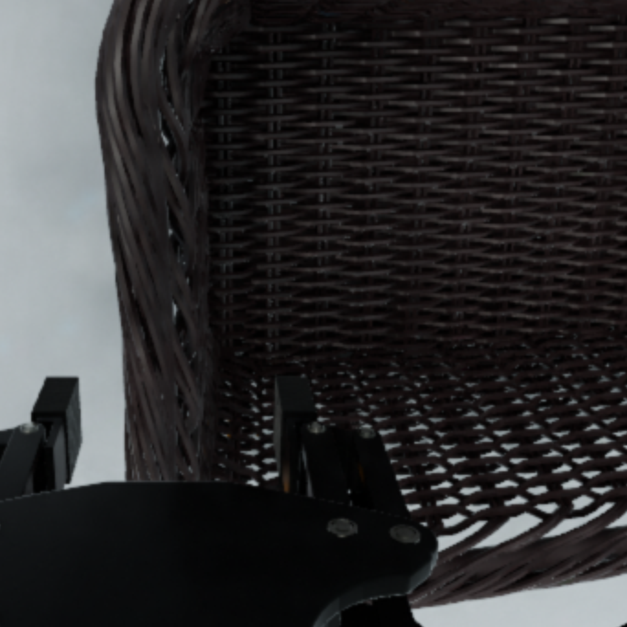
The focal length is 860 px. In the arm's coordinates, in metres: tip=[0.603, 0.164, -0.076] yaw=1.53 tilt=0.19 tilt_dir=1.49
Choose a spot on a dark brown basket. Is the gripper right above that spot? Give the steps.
Dark brown basket: pixel (567, 217)
Where the gripper would land: (174, 406)
Gap right in the picture ≈ 0.168 m
Gap up in the picture ≈ 0.015 m
Picture right, in the arm's axes = (cos(yaw), sin(yaw)) = (cos(1.53), sin(1.53)) = (0.041, 0.999)
Picture up, in the arm's axes = (-sin(yaw), cos(yaw)) = (-0.999, 0.041)
Move = gap right · picture right + gap up · picture up = 0.168 · (0.041, 0.999) + 0.015 · (-0.999, 0.041) = (-0.008, 0.168) m
Goal = tip + move = (0.603, 0.164) + (-0.008, 0.168) = (0.595, 0.332) m
Distance to move = √((-0.008)² + 0.168²) = 0.168 m
Lined up (within 0.02 m)? 0.168 ≥ 0.02, so no
